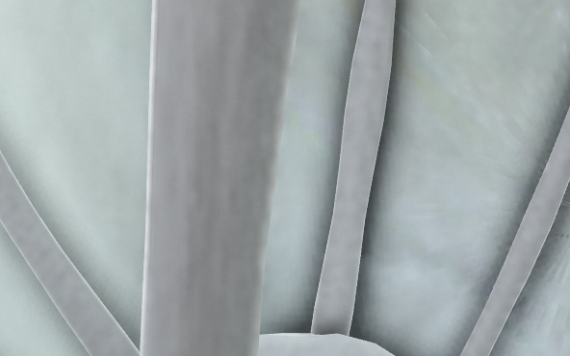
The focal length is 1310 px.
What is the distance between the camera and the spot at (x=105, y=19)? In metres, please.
Approximately 0.137 m.

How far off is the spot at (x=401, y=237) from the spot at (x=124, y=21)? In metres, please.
Approximately 0.037 m.

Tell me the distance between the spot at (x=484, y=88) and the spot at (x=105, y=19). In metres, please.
Approximately 0.041 m.

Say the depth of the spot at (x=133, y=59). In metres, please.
Approximately 0.136 m.

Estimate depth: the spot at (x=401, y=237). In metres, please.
Approximately 0.127 m.

